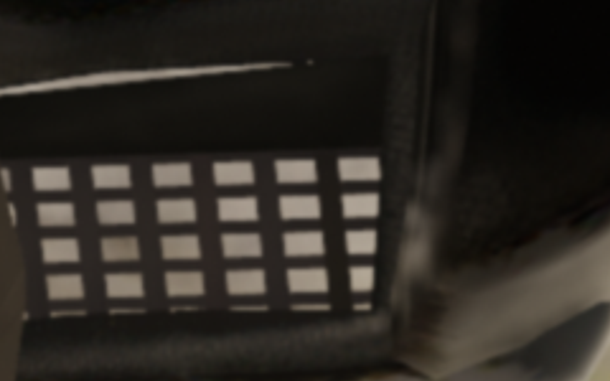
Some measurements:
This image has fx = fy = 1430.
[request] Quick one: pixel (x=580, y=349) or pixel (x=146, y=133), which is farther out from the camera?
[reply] Pixel (x=146, y=133).
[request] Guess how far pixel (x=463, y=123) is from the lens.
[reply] 11.8cm.
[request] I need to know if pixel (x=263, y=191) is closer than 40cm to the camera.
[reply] Yes.
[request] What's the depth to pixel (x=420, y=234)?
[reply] 12.3cm.
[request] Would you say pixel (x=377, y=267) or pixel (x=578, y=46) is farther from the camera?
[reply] Pixel (x=377, y=267).
